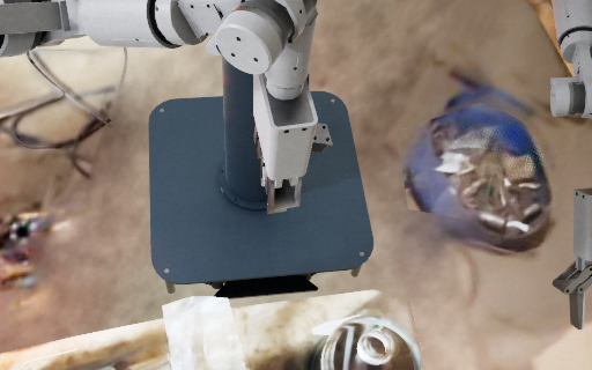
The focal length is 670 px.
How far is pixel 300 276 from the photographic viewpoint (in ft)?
5.517

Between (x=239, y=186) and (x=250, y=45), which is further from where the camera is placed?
(x=239, y=186)

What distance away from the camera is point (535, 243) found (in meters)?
1.919

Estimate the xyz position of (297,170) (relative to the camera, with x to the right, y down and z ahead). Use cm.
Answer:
(0.2, -1.5, 67.3)

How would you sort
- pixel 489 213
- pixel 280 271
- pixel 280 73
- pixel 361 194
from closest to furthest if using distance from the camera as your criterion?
pixel 280 73
pixel 280 271
pixel 361 194
pixel 489 213

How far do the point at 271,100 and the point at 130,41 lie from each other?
135 millimetres

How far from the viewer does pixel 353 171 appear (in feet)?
5.610

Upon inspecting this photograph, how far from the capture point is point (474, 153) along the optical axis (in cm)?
192.6

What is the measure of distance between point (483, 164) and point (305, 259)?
0.668 metres

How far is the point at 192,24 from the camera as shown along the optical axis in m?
0.541

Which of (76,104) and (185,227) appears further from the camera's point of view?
(76,104)

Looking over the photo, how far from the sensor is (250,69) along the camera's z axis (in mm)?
491

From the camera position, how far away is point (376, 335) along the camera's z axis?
902mm

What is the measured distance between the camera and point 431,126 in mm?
1915

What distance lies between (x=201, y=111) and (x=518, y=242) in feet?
3.161

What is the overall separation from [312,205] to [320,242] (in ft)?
0.334

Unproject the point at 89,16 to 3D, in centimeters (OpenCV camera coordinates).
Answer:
(-17.8, -14.5, 57.6)
